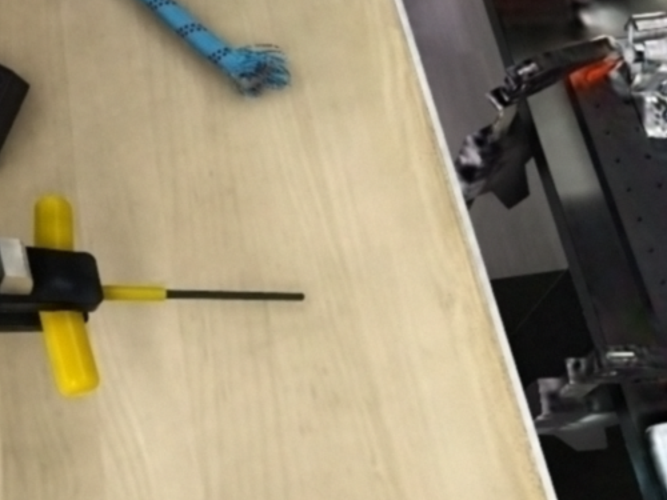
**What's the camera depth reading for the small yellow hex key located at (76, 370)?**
It's roughly 253 mm from the lens.

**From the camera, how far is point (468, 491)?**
Somewhere near 324 mm.

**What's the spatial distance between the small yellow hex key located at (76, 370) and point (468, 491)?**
Roughly 179 mm.

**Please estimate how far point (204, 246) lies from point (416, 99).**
It comes to 147 mm.

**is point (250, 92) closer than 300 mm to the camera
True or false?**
false

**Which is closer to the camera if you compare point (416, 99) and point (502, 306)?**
Closer: point (416, 99)

